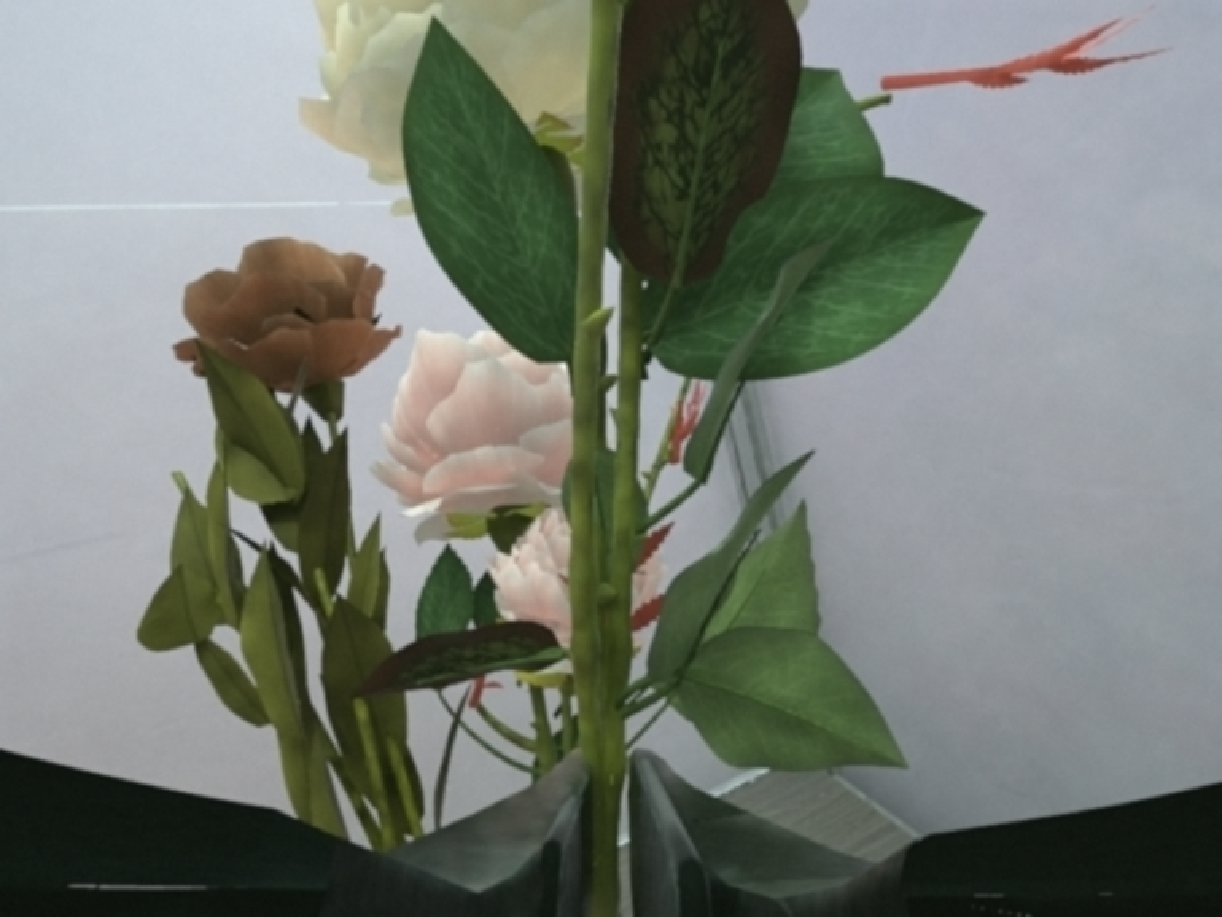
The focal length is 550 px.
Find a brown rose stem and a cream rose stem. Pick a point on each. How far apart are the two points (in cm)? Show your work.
Brown rose stem: at (325, 317), depth: about 15.1 cm
Cream rose stem: at (742, 196), depth: about 7.4 cm
Gap across the image: about 9.6 cm
Depth gap = 15.1 - 7.4 = 7.7 cm
Total distance = sqrt(gap across the image^2 + depth gap^2) = sqrt(9.6^2 + 7.7^2) = 12.3 cm
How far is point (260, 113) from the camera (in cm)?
42.9
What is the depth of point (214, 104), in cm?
41.9
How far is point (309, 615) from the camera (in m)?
0.43
